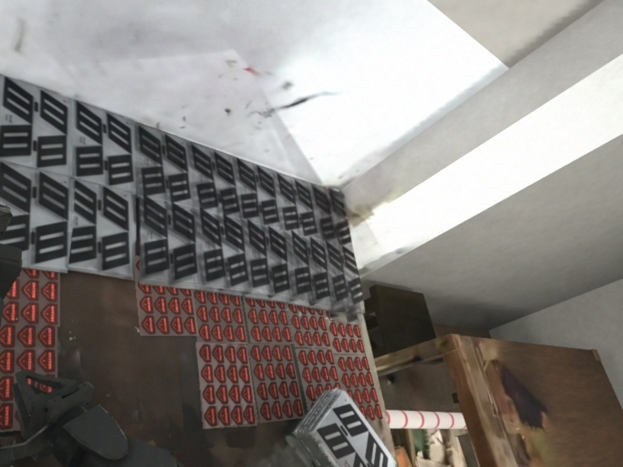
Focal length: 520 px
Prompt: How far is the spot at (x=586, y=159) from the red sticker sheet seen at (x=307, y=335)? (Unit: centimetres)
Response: approx 113.8 centimetres

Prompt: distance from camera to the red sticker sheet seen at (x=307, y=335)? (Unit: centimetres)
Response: 123.2 centimetres from the camera.

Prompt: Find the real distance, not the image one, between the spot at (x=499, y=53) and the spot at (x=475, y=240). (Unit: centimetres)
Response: That's roughly 107.6 centimetres.

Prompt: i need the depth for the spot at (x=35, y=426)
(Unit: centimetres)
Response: Roughly 66.6 centimetres from the viewpoint.

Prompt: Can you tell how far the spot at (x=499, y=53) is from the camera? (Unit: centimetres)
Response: 119.0 centimetres from the camera.

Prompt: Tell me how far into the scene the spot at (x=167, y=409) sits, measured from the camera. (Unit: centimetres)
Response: Roughly 91.7 centimetres.

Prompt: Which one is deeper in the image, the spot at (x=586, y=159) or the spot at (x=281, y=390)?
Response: The spot at (x=586, y=159) is farther.

